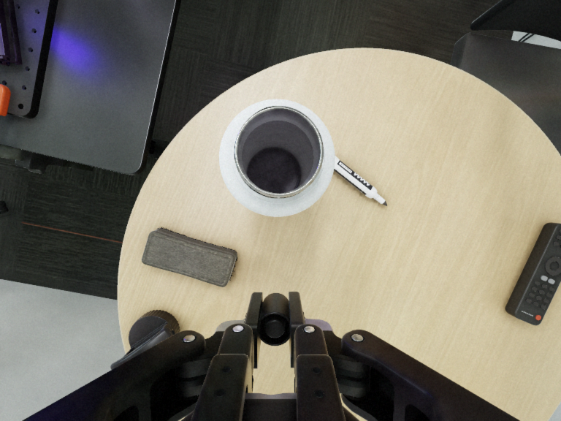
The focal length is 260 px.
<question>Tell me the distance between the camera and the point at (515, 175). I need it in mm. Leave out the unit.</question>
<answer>414</answer>
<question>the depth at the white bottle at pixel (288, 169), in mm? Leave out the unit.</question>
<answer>388</answer>
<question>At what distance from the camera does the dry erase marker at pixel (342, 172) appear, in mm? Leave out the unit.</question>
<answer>385</answer>
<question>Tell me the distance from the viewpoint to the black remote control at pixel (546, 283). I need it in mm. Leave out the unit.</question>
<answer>403</answer>
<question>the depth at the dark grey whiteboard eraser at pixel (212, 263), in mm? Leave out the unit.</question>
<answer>375</answer>
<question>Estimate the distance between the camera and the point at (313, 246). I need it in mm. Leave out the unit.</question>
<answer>409</answer>
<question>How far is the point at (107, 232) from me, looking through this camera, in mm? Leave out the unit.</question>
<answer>1071</answer>
